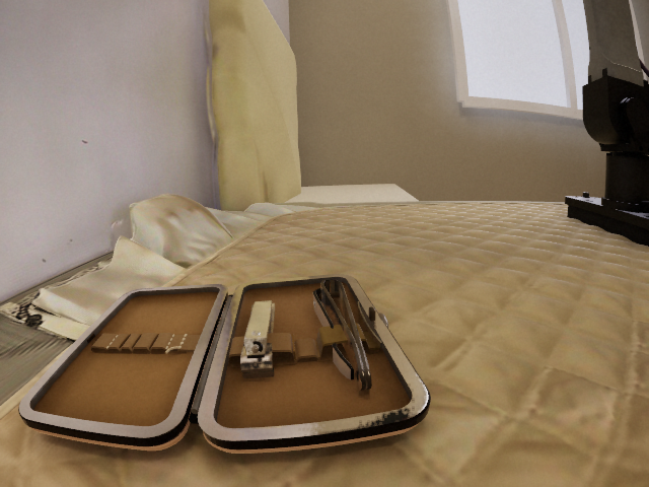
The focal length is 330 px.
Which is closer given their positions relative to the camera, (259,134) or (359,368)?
(359,368)

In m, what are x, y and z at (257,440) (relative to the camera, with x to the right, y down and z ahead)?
(-0.015, 0.044, 0.063)

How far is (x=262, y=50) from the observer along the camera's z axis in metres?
0.648

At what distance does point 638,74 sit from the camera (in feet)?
0.638

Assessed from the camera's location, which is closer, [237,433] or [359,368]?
[237,433]

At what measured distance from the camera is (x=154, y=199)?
13.20 inches

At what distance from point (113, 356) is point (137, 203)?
259mm

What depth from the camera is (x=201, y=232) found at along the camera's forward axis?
1.007 feet

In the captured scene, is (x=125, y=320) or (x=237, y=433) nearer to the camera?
(x=237, y=433)

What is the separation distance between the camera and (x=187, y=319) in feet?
0.442

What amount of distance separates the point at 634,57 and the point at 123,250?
0.543 metres

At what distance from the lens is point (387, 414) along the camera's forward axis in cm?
7.0

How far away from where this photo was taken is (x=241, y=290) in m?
0.152

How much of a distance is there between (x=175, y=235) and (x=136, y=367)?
204 mm

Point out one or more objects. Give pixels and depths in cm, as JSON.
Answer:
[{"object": "manicure case", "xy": [101, 387], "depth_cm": 8.3}, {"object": "small silver nail clipper", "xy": [254, 344], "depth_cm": 9.8}]

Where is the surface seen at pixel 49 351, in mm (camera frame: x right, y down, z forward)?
(-146, 57, 123)

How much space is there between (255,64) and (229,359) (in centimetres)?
67.9

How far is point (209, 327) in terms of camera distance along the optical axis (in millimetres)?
117
